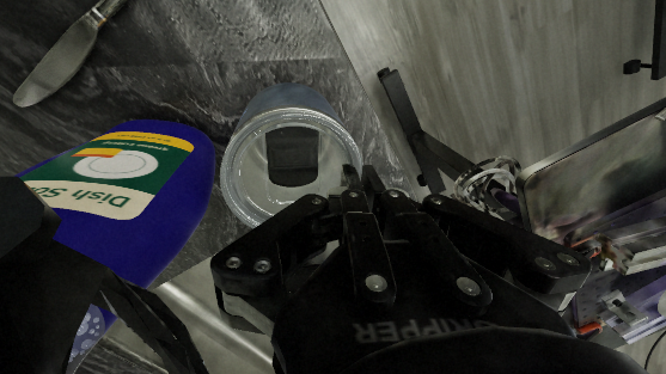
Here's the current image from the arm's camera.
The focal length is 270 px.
**Question:** what's the real distance the knife at (60, 55) to point (611, 218)
**Answer:** 26.9 in

**Question:** what's the real distance point (613, 29) to point (99, 200)
**Answer:** 68.9 in

**Question:** what's the real distance point (372, 102) to point (0, 65)
**Answer:** 42.1 in

